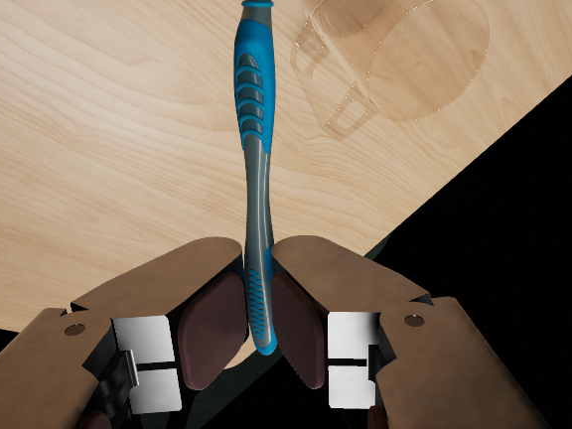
The distance from the camera to the spot at (386, 270) comes out to 6.4in.
The distance from the camera to the clear cup located at (371, 44) comes out to 11.2in.
The distance from the camera to the spot at (145, 96) comes out to 14.4in.
